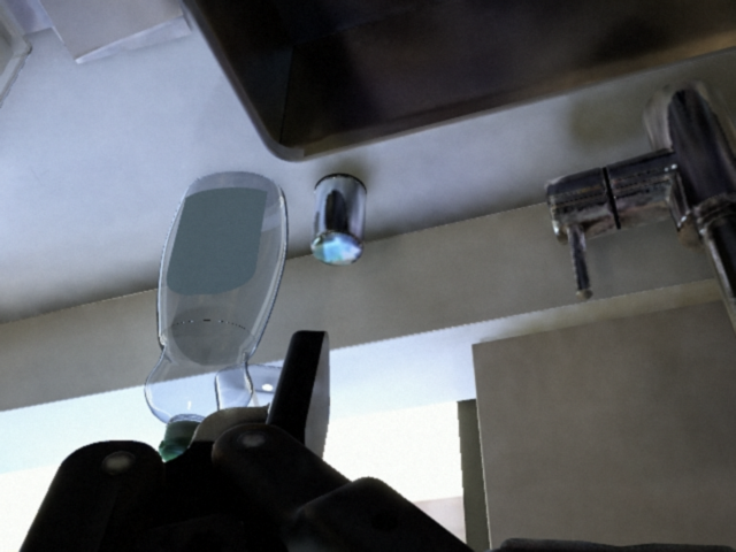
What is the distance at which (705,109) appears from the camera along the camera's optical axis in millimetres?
479

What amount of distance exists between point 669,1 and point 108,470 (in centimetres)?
54.8

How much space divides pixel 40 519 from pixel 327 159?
1.573 ft

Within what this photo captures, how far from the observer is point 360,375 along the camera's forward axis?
592 millimetres

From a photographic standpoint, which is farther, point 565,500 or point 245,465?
point 565,500

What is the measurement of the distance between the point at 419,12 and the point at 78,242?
0.346 meters

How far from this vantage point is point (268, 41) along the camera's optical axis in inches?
23.94

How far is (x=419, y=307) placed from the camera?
0.565 metres

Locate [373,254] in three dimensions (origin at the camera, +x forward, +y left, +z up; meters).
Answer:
(0.616, -0.004, 0.017)

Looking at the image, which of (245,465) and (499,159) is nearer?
(245,465)

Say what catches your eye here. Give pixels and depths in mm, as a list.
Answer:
- faucet [690,192]: 447 mm
- chrome cap [336,207]: 546 mm
- dish soap bottle [221,209]: 540 mm

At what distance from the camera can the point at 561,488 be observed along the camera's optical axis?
468 mm

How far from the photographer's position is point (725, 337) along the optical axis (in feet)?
1.627

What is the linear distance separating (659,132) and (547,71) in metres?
0.091

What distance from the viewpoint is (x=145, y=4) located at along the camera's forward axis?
435 millimetres

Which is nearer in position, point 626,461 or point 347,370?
point 626,461

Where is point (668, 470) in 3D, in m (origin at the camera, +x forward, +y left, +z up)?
(0.454, -0.180, -0.117)

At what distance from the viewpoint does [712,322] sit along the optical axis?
506mm
